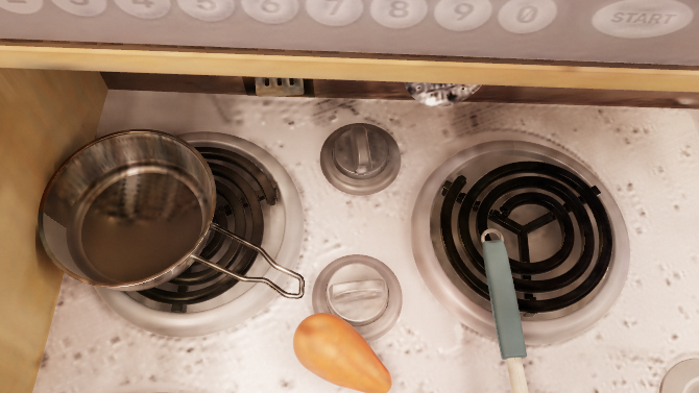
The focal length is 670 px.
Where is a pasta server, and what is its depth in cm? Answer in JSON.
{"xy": [514, 339], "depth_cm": 36.0}
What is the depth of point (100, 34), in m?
0.179
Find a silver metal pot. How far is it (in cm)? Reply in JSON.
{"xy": [161, 203], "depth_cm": 40.5}
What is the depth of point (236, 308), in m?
0.384
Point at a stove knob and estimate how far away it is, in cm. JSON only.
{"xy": [361, 287], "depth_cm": 38.0}
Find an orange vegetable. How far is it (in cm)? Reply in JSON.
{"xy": [341, 367], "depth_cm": 35.2}
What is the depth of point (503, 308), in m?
0.369
